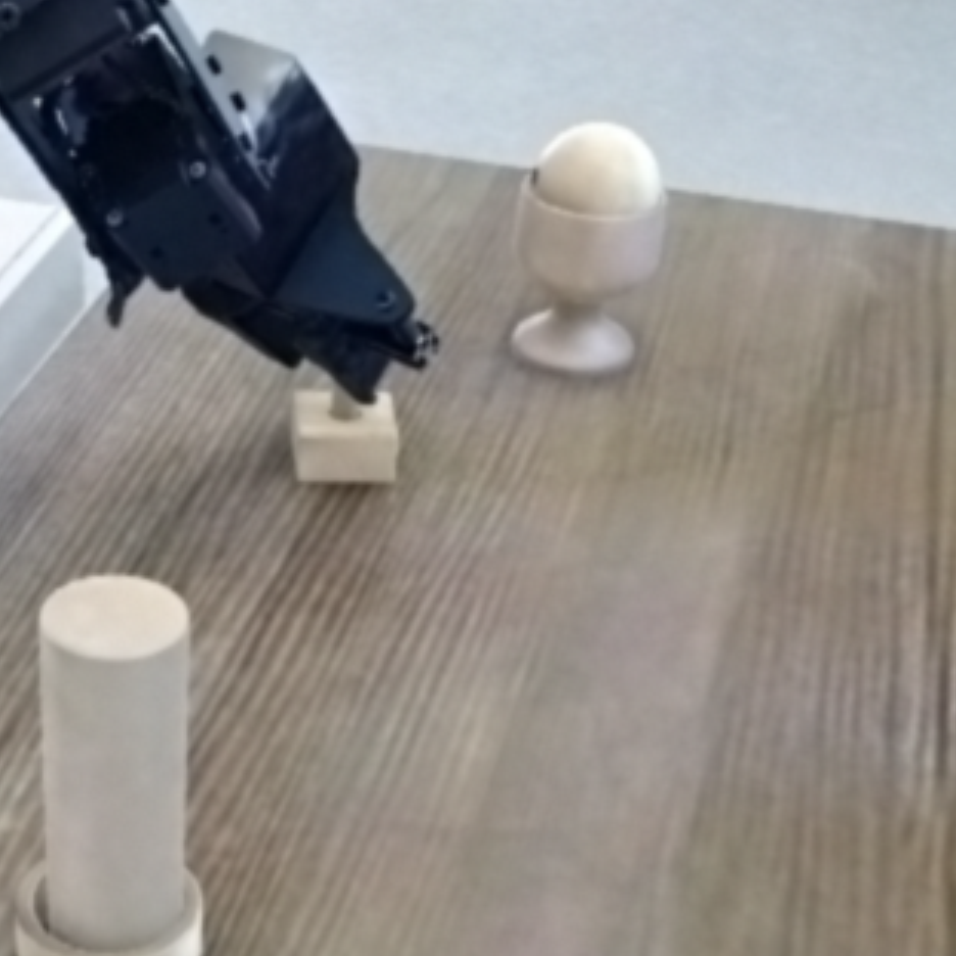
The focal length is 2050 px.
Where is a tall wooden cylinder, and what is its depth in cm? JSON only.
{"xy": [127, 654], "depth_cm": 39.2}
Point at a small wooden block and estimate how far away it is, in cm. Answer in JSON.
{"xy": [353, 442], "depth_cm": 61.7}
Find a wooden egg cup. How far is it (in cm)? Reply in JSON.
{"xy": [614, 246], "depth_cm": 65.2}
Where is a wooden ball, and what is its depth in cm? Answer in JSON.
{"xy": [611, 179], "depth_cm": 64.4}
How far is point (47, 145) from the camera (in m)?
0.478
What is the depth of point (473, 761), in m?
0.519
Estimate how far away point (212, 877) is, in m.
0.480
